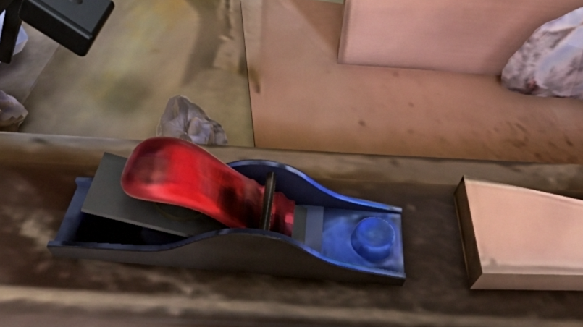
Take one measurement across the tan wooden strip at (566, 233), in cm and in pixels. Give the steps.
Physical span ~ 5.0 cm
Endpoints: (566, 290), (567, 197)
Span in the image = sqrt((567 - 566)**2 + (290 - 197)**2) = 93 px
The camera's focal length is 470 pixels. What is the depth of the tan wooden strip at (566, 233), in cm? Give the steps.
Distance = focal length * physical span / span in the image = 470 * 5.0 / 93 = 25.3 cm
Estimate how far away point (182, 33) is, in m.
0.471
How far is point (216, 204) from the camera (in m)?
0.204
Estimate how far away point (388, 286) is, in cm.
23.4
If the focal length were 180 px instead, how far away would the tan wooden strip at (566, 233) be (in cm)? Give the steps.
Distance = focal length * physical span / span in the image = 180 * 5.0 / 93 = 9.7 cm
